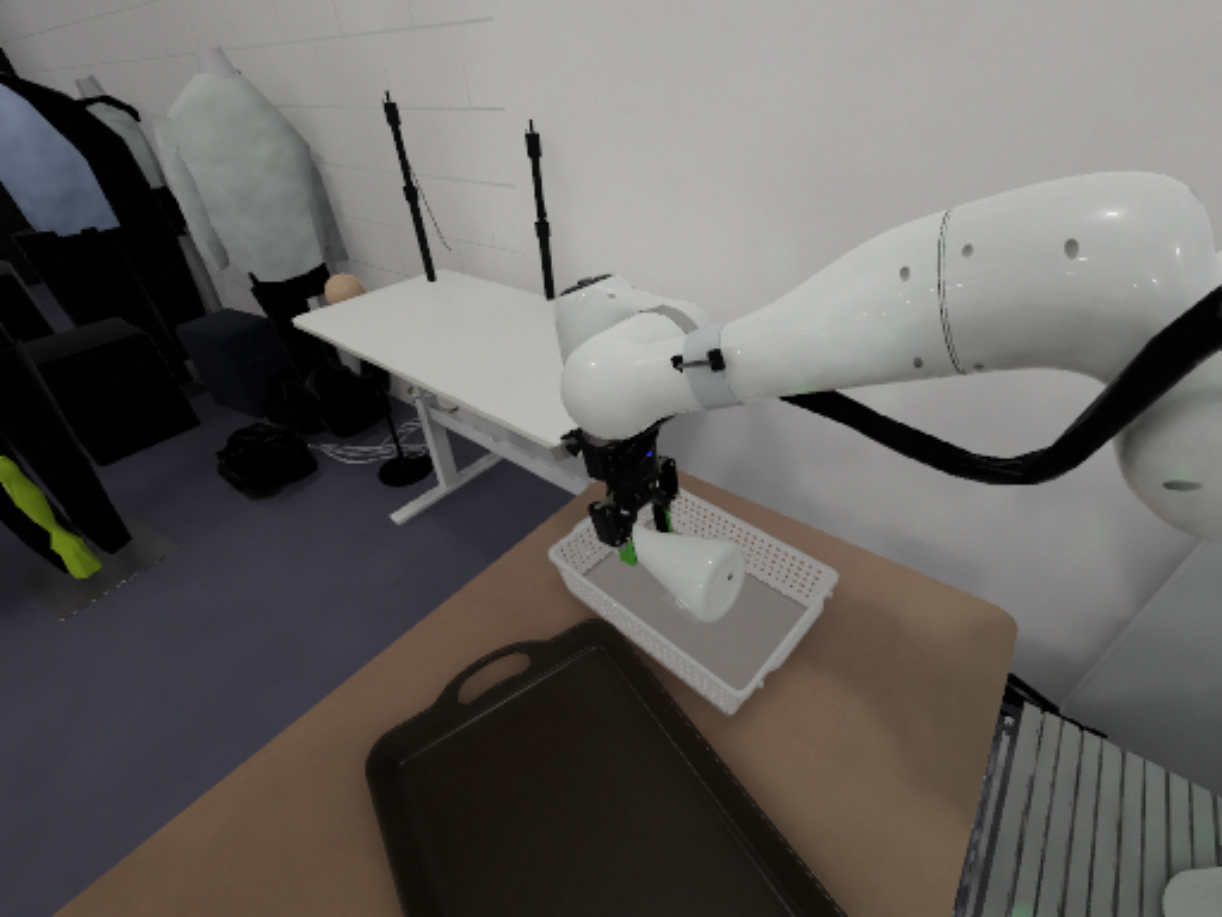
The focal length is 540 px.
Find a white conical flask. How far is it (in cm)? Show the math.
Location: (700, 581)
Opposite edges: (647, 568), (742, 586)
Apparent span = √((742 − 647)² + (586 − 568)²) = 97 px
Physical span ≈ 12.0 cm
Depth = focal length × physical span / apparent span = 540 × 12.0 / 97 = 66.8 cm
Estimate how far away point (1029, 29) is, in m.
0.835
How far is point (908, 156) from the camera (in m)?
1.009
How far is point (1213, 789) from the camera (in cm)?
120.2
